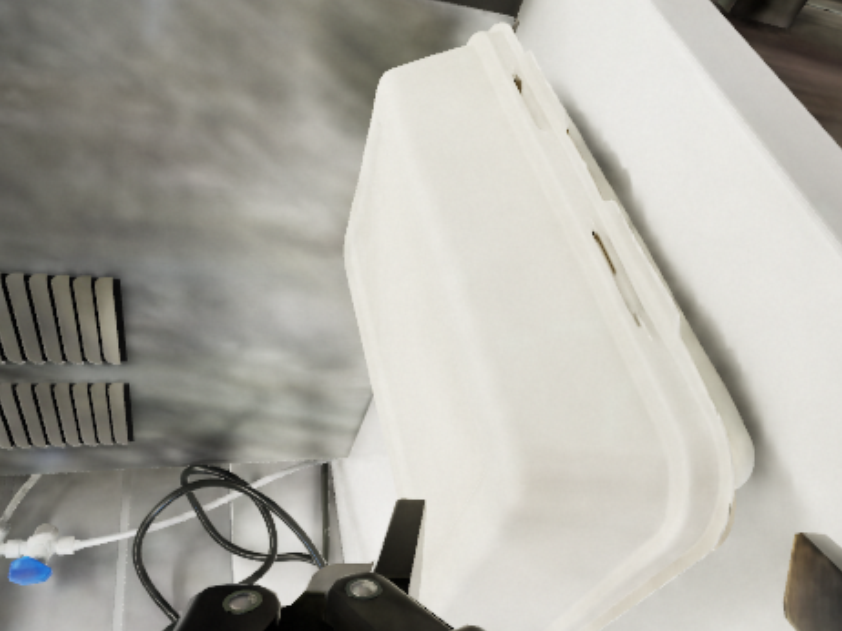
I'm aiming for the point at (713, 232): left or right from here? right
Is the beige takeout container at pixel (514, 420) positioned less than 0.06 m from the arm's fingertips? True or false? true
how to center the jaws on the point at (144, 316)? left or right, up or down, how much left by 0.250 m and up by 0.019 m
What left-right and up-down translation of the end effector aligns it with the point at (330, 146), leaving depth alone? left by 0.110 m and up by 0.122 m
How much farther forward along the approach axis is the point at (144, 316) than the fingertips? approximately 0.279 m
